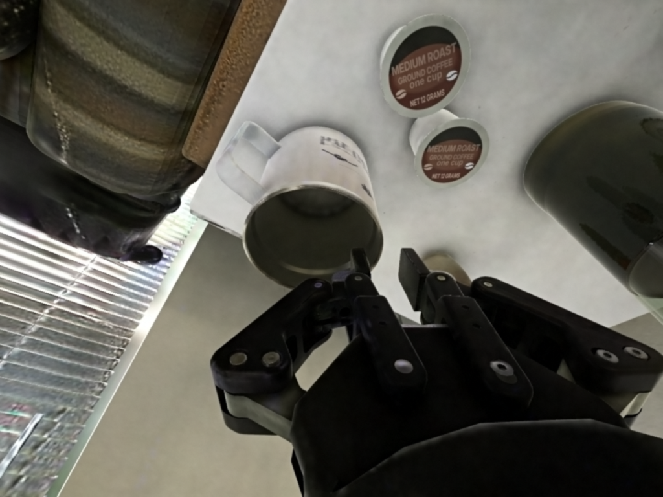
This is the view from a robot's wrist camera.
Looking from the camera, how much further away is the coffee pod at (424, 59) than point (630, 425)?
6.6cm

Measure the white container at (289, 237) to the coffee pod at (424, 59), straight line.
15.2cm

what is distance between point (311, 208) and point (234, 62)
13.3cm

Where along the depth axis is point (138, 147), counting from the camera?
27.7cm

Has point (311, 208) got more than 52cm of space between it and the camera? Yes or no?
no

